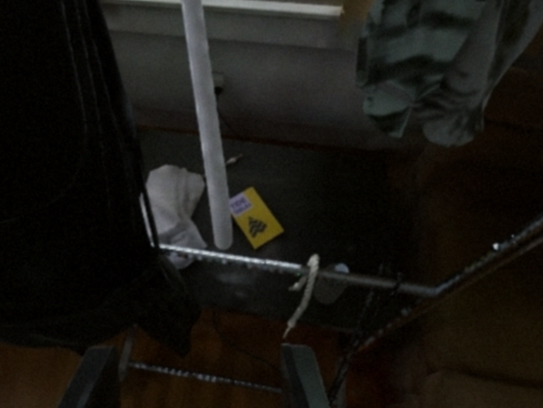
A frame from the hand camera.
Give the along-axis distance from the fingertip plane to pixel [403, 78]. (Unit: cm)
Around 16.1 centimeters forward.
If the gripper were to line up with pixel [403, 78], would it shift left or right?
Hmm, right.
